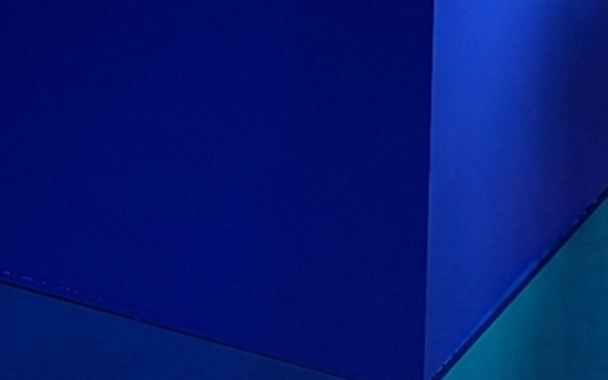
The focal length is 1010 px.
1. Guess how far the surface at (513, 82) is from the lens. Reply in plain English.
Roughly 409 mm from the viewpoint.
2. What's the range from the camera to the surface at (434, 379)? Reply in plain English.
388 mm from the camera.
3. Looking at this photo, what's the depth of the surface at (373, 218)? Reply in plain English.
Roughly 367 mm from the viewpoint.
